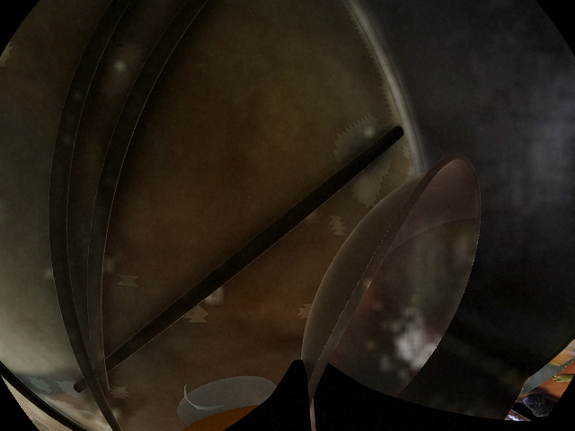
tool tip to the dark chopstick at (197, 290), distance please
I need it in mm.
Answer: 52
